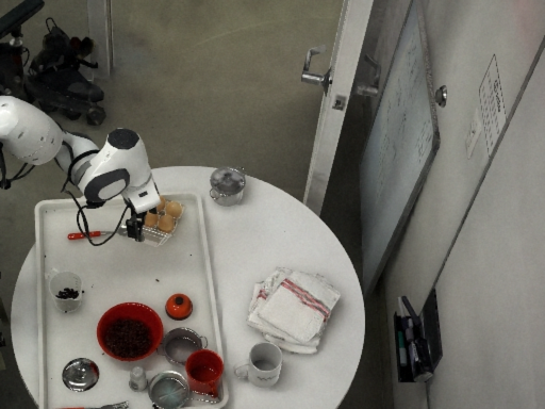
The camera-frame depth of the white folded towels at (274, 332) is 2.53 meters.
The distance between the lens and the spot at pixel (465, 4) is 2.58 meters.
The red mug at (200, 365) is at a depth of 2.49 meters.
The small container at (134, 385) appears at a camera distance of 2.42 meters.
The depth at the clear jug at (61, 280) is 2.54 meters.
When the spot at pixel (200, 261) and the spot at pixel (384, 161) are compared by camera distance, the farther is the spot at pixel (384, 161).
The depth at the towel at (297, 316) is 2.53 meters.
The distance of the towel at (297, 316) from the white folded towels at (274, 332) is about 0.07 meters.
